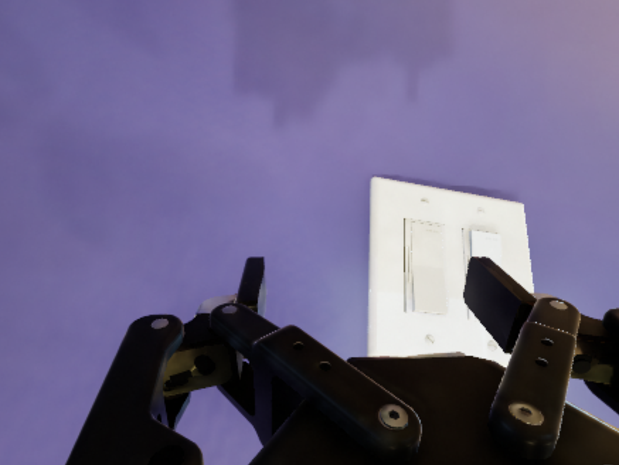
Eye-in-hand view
How far is the light switch paddle seen at column 429, row 255 from me, looking through this camera?
Approximately 26.2 cm.
Is the spot at pixel column 456, row 450 nearer to the camera than the spot at pixel column 104, row 185, or the other way round?
The spot at pixel column 456, row 450 is closest.
Depth of the spot at pixel column 547, row 279 from the viewer?
Depth: 29.0 cm.
What is the depth separation between the spot at pixel column 497, row 410 and the spot at pixel column 398, row 329, the farther of the two?
16.8 cm farther.
Next, the distance between the spot at pixel column 398, row 329 and the light switch paddle seen at column 429, row 255.
It comes to 5.7 cm.
Quick one: depth of the spot at pixel column 104, row 445?
Roughly 6.9 cm.
Tell me the distance from the viewpoint to the spot at pixel column 584, row 433.
Roughly 7.6 cm.
